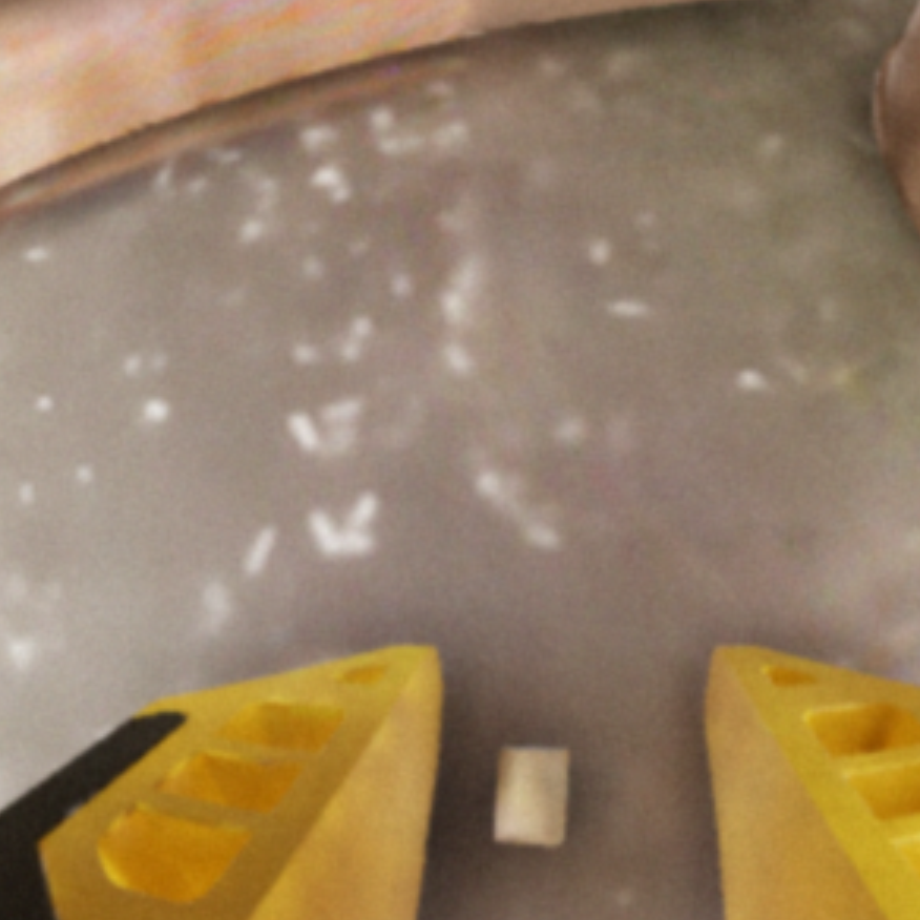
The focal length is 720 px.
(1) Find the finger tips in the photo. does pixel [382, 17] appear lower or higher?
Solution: Higher
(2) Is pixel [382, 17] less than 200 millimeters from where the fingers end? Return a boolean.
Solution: True
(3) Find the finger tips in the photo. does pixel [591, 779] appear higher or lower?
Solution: Lower
